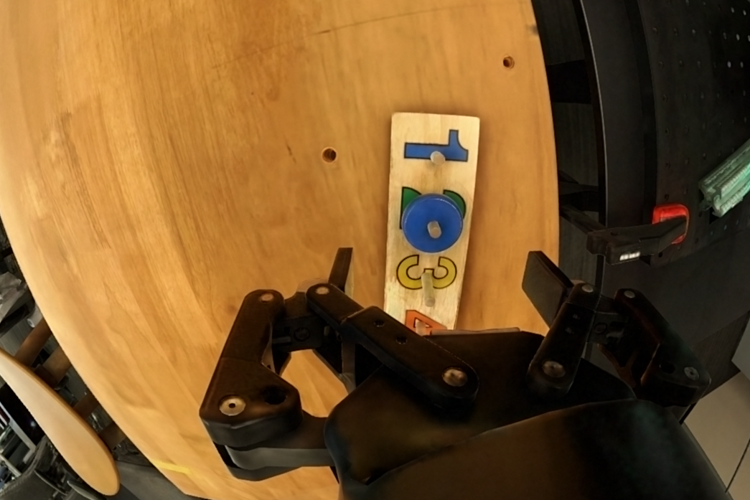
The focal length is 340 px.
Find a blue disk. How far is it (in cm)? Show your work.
Pixel: (418, 238)
Edge pixels: (401, 223), (463, 223)
Size in the image = 463 - 401 = 62 px
Physical size: about 3.8 cm
Distance from the camera = focal length * physical size / size in the image = 340 * 3.8 / 62 = 20.8 cm
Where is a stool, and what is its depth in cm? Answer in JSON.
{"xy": [77, 447], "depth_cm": 37.9}
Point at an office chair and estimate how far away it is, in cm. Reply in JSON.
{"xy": [147, 489], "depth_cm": 88.3}
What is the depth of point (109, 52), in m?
0.190
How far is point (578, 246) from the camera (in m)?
1.055
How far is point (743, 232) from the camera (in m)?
0.211
